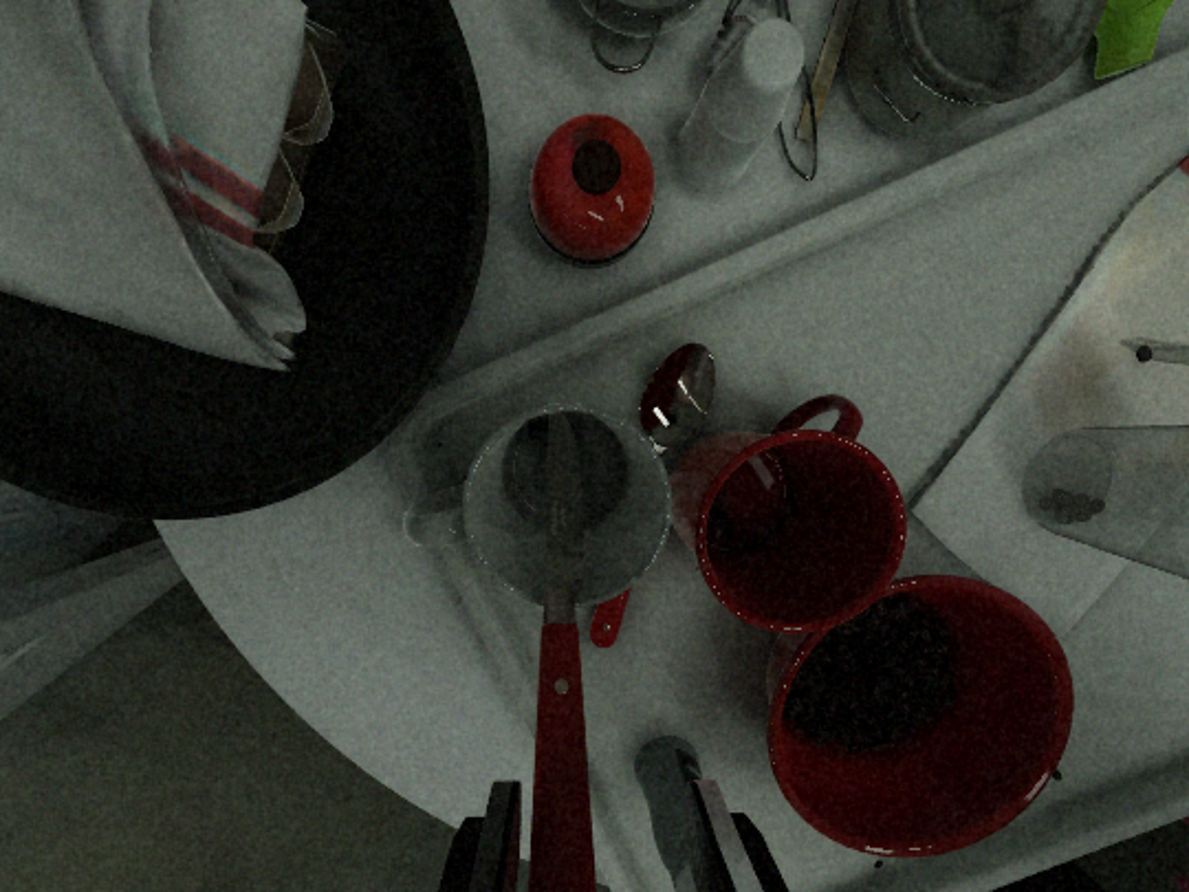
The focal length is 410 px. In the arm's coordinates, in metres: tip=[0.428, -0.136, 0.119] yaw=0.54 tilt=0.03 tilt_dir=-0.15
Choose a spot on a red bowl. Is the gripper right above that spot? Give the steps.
Red bowl: pixel (888, 809)
Spot straight below the gripper: (576, 562)
Offset right in the image ≈ 0.184 m
Offset up in the image ≈ -0.140 m
Image right, in the arm's axes = (cos(yaw), sin(yaw)) = (cos(0.54), sin(0.54)) = (0.858, 0.514)
Image up, in the arm's axes = (-sin(yaw), cos(yaw)) = (-0.514, 0.858)
Move = offset right × image right + offset up × image up = 0.184 × (0.858, 0.514) + (-0.140) × (-0.514, 0.858) = (0.230, -0.026) m
New position = tip + move = (0.428, -0.136) + (0.230, -0.026) = (0.658, -0.162) m
Distance to move = √(0.230² + (-0.026)²) = 0.231 m
Lined up (within 0.02 m)? 0.231 ≥ 0.02, so no
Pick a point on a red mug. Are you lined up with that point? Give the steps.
Red mug: pixel (813, 498)
Spot straight below the gripper: (576, 562)
Offset right in the image ≈ 0.133 m
Offset up in the image ≈ 0.047 m
Image right, in the arm's axes = (cos(yaw), sin(yaw)) = (cos(0.54), sin(0.54)) = (0.858, 0.514)
Image up, in the arm's axes = (-sin(yaw), cos(yaw)) = (-0.514, 0.858)
Move = offset right × image right + offset up × image up = 0.133 × (0.858, 0.514) + 0.047 × (-0.514, 0.858) = (0.090, 0.109) m
New position = tip + move = (0.428, -0.136) + (0.090, 0.109) = (0.518, -0.027) m
Distance to move = √(0.090² + 0.109²) = 0.141 m
Lined up (within 0.02 m)? 0.141 ≥ 0.02, so no
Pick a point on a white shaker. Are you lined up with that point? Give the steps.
White shaker: pixel (743, 115)
Spot straight below the gripper: (576, 562)
Offset right in the image ≈ 0.071 m
Offset up in the image ≈ 0.227 m
Image right, in the arm's axes = (cos(yaw), sin(yaw)) = (cos(0.54), sin(0.54)) = (0.858, 0.514)
Image up, in the arm's axes = (-sin(yaw), cos(yaw)) = (-0.514, 0.858)
Move = offset right × image right + offset up × image up = 0.071 × (0.858, 0.514) + 0.227 × (-0.514, 0.858) = (-0.056, 0.231) m
New position = tip + move = (0.428, -0.136) + (-0.056, 0.231) = (0.372, 0.095) m
Distance to move = √((-0.056)² + 0.231²) = 0.238 m
Lined up (within 0.02 m)? 0.238 ≥ 0.02, so no
